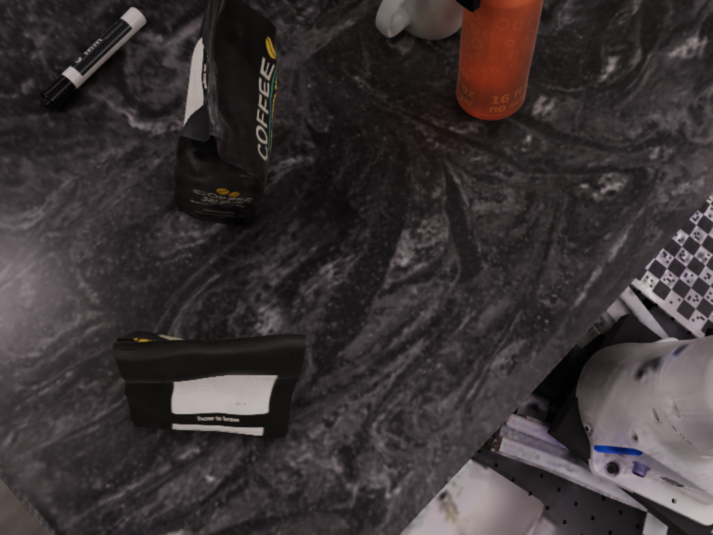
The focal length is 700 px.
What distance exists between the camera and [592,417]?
772mm

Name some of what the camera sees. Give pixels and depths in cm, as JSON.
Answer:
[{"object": "black packet", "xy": [245, 386], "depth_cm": 51.6}, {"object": "black white marker", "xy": [117, 35], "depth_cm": 63.3}]

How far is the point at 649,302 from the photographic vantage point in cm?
92.3

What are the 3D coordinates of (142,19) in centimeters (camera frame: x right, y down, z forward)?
(-19.6, -22.8, 64.4)

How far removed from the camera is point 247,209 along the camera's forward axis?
23.20 inches

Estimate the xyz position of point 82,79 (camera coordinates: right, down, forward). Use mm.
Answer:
(-243, -167, 623)

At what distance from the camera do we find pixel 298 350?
18.90 inches

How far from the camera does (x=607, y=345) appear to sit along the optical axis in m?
0.821

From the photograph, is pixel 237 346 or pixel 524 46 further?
pixel 524 46

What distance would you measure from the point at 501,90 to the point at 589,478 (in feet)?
1.483

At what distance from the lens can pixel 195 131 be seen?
45.0 cm

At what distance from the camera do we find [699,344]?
64.2cm

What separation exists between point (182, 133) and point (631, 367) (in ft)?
1.712

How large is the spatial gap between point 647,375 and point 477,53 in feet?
1.168

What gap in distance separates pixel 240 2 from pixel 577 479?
618 millimetres

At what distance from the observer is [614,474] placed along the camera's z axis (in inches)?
30.62

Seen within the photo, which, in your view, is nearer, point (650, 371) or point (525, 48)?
point (525, 48)

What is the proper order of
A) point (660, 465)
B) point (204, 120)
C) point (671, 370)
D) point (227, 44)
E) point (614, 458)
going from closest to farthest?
point (204, 120) → point (227, 44) → point (671, 370) → point (660, 465) → point (614, 458)
